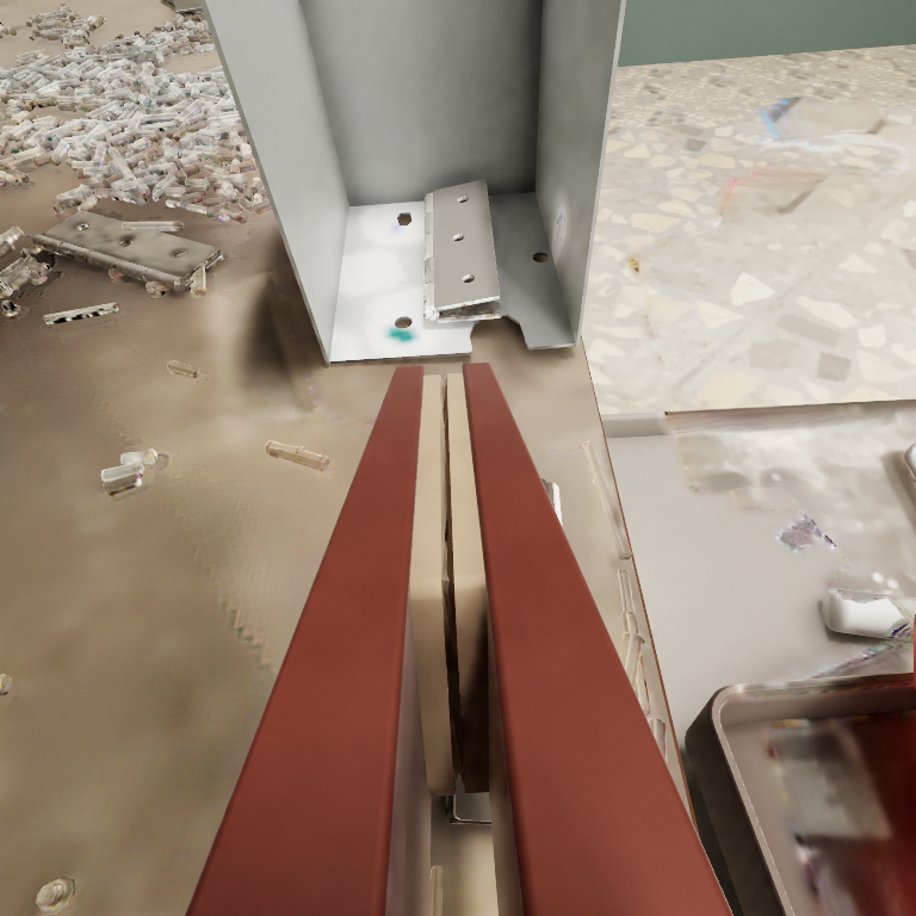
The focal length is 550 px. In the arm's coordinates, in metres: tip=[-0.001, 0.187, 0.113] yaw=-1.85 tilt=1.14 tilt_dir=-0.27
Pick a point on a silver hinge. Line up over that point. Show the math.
Silver hinge: at (94, 245)
Spot straight below the gripper: (455, 572)
Gap right in the picture ~ -0.106 m
Gap up in the picture ~ 0.113 m
Picture right, in the arm's axes = (cos(yaw), sin(yaw)) = (cos(-1.85), sin(-1.85)) = (-0.276, -0.961)
Picture up, in the arm's axes = (-sin(yaw), cos(yaw)) = (0.961, -0.276)
Move = gap right * picture right + gap up * picture up = -0.106 * (-0.276, -0.961) + 0.113 * (0.961, -0.276) = (0.138, 0.071) m
Target = tip + move = (-0.001, 0.187) + (0.138, 0.071) = (0.137, 0.258) m
Length of the move = sqrt(0.138**2 + 0.071**2) = 0.155 m
Lined up to begin with (within 0.02 m)? 0.155 >= 0.02, so no
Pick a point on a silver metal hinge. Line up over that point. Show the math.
Silver metal hinge: at (464, 218)
Spot straight below the gripper: (455, 572)
Gap right in the picture ~ 0.007 m
Gap up in the picture ~ 0.107 m
Picture right, in the arm's axes = (cos(yaw), sin(yaw)) = (cos(-1.85), sin(-1.85)) = (-0.276, -0.961)
Picture up, in the arm's axes = (-sin(yaw), cos(yaw)) = (0.961, -0.276)
Move = gap right * picture right + gap up * picture up = 0.007 * (-0.276, -0.961) + 0.107 * (0.961, -0.276) = (0.101, -0.036) m
Target = tip + move = (-0.001, 0.187) + (0.101, -0.036) = (0.100, 0.151) m
Length of the move = sqrt(0.101**2 + (-0.036)**2) = 0.107 m
Lined up to begin with (within 0.02 m)? 0.107 >= 0.02, so no
